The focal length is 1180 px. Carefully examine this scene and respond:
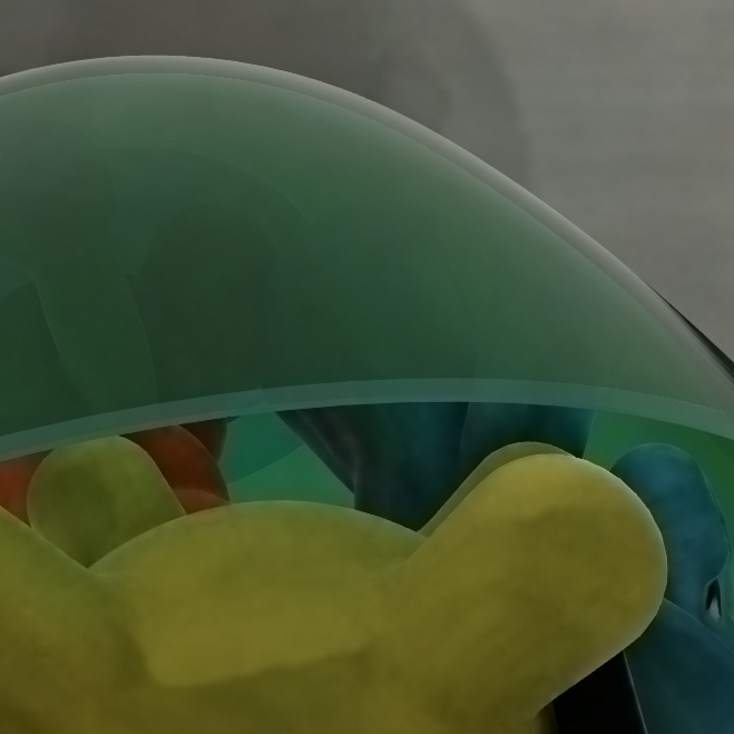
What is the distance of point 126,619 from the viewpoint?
0.246 feet

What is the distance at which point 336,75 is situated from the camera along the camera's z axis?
15.8 cm

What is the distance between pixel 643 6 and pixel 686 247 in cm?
5.0

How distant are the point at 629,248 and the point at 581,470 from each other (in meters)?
0.14

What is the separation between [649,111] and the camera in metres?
0.18

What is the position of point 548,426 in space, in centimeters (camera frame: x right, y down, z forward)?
(1.9, 0.7, 12.8)

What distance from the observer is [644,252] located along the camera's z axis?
0.658ft

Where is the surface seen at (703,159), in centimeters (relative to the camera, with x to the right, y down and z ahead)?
(5.1, -3.1, 18.8)

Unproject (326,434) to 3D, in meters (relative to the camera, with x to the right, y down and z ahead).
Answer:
(-0.005, 0.009, 0.157)

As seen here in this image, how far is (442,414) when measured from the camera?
0.457 feet

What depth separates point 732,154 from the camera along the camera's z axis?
7.44 inches

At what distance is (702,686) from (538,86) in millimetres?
93

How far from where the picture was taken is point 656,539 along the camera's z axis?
0.07 m

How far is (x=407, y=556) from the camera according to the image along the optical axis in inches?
3.27

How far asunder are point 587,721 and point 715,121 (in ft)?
0.41

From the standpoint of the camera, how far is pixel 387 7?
0.15m

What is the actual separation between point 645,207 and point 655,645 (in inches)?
3.96
